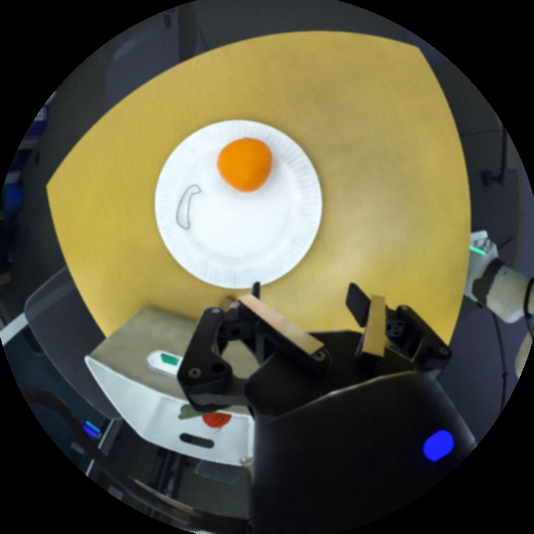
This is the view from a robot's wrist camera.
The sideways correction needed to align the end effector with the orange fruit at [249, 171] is 5.2 cm to the left.
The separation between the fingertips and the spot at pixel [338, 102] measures 26.0 cm.
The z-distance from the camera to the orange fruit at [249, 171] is 17.0 cm.
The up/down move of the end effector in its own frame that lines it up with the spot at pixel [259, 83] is 25.5 cm up.
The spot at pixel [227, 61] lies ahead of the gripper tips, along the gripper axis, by 9.9 cm.
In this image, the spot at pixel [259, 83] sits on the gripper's left.
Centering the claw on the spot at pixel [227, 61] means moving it 9.4 cm to the left and 31.0 cm up.
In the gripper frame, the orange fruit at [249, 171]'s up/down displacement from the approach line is 10.7 cm up.
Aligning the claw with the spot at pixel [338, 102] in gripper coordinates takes 6.6 cm to the right and 23.2 cm up.
